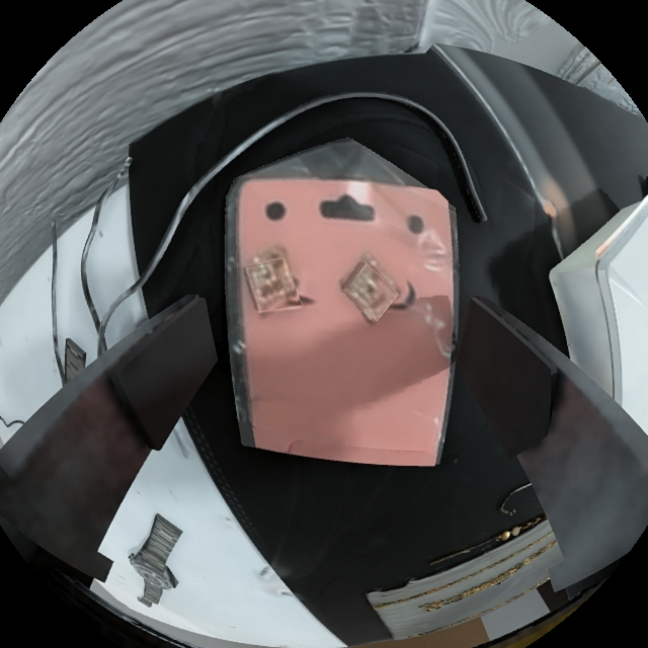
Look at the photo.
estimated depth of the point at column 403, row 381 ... 3.4 inches
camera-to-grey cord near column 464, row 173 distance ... 3.1 inches
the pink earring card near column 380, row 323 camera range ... 3.3 inches
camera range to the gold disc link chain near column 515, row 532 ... 3.6 inches
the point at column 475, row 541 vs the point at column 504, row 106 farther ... The point at column 475, row 541
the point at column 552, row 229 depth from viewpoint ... 3.2 inches
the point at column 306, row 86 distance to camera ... 3.2 inches
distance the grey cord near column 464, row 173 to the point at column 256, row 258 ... 3.3 inches
